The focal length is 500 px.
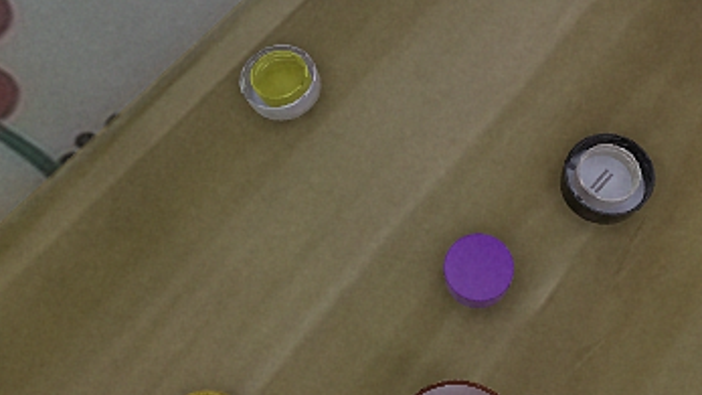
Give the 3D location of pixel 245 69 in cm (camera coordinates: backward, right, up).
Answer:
(-28.9, -5.2, 6.6)

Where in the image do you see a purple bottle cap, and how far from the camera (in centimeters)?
(470, 260), 21.5 centimeters

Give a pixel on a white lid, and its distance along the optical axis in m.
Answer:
(284,114), 0.279 m

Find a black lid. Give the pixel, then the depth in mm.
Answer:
(595, 140), 233 mm

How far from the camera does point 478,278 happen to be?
0.693ft

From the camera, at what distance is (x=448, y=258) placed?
21.8 centimetres

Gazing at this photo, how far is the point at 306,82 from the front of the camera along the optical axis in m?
0.277

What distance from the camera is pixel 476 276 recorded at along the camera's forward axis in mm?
212

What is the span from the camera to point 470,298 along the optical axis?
0.209 metres

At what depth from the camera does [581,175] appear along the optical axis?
9.20 inches

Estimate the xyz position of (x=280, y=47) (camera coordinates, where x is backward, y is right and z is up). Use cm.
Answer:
(-29.0, -3.5, 7.9)

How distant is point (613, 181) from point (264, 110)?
182 millimetres

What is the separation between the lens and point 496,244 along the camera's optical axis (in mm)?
215

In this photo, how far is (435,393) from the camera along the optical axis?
0.097 m
